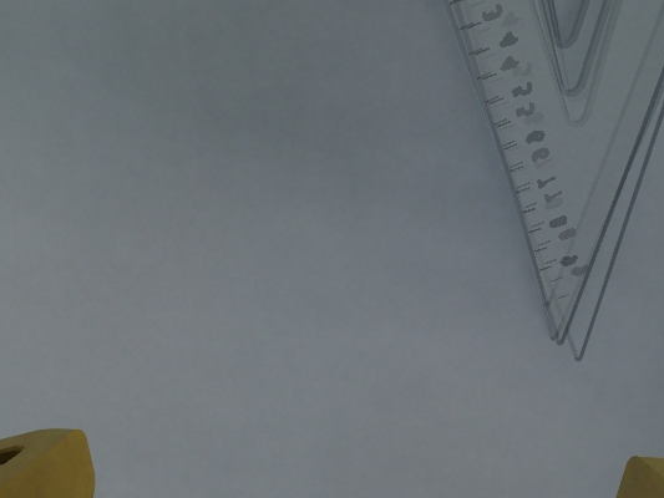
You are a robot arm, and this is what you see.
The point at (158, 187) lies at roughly 14 centimetres from the camera.
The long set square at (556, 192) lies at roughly 13 centimetres from the camera.
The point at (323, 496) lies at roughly 18 centimetres from the camera.
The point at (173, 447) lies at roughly 18 centimetres from the camera.
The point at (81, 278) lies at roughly 15 centimetres from the camera.
